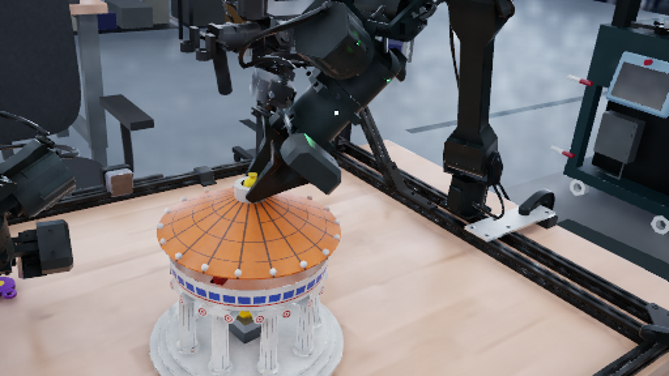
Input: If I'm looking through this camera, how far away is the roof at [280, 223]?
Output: Approx. 0.690 m
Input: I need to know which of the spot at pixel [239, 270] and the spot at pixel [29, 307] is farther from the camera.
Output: The spot at pixel [29, 307]
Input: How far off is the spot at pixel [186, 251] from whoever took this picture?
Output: Approx. 0.664 m
